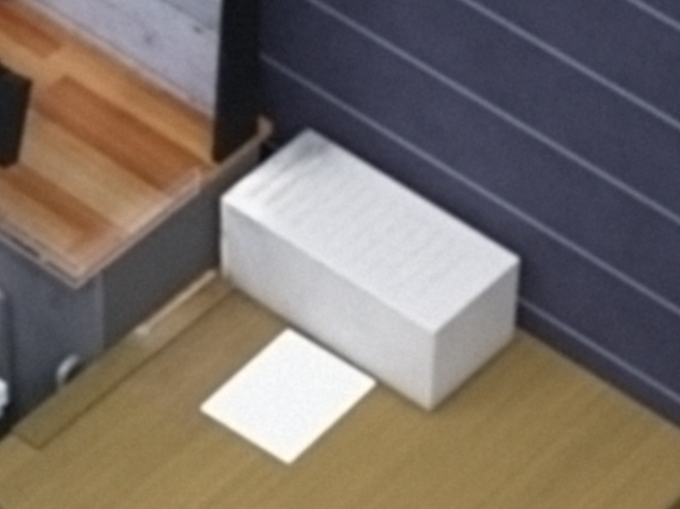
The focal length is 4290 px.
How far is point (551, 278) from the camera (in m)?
4.35
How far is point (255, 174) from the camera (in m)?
4.41
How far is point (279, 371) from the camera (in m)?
4.38
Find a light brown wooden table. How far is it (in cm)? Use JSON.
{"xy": [66, 399], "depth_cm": 434.3}
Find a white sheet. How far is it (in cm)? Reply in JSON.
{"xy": [287, 406], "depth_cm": 434.9}
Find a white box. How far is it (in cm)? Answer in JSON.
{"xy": [305, 209], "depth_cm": 437.3}
